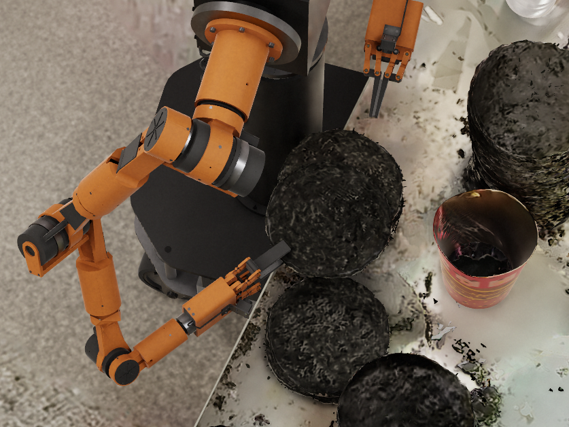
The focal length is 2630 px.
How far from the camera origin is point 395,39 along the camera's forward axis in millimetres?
4394

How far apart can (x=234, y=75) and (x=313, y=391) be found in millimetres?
761

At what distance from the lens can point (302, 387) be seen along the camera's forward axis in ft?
14.439

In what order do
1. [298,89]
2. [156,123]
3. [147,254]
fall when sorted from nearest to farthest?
[156,123], [298,89], [147,254]

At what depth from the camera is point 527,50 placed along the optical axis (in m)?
4.274

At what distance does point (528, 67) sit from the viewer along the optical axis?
426.3cm

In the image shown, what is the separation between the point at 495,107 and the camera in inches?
166.85

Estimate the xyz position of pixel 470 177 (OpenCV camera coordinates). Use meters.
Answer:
(0.321, -0.063, 4.528)

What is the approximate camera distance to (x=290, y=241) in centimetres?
436.8

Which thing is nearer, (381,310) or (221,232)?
(381,310)

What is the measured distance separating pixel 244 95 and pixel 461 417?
2.196ft

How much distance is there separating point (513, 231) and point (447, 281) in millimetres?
139

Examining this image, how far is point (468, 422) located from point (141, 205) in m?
0.953

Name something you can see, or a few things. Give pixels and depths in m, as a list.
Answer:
- large dark disc [350,219]: 4.382 m

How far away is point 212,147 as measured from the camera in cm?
379.1

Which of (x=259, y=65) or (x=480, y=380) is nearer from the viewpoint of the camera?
(x=259, y=65)

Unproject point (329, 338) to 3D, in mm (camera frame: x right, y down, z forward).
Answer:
(76, 211, 4427)

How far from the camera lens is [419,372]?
4.164 m
